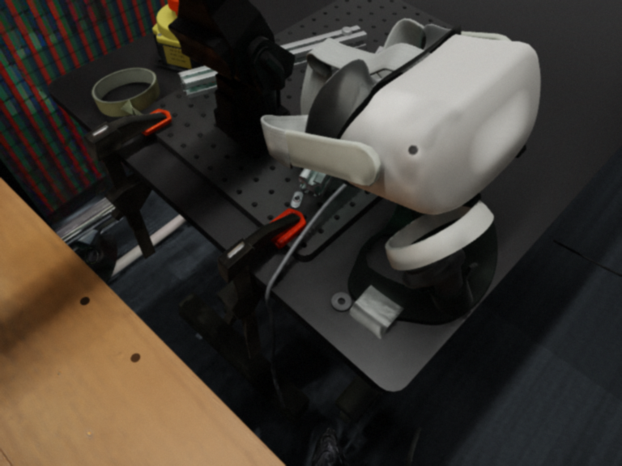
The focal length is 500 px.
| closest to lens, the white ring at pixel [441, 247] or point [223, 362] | The white ring at pixel [441, 247]. |
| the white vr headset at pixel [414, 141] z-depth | 322 mm. |
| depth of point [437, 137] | 320 mm. |
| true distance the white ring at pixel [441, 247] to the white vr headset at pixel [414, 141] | 86 mm. |
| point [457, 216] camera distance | 436 mm. |
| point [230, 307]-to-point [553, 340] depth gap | 850 mm. |
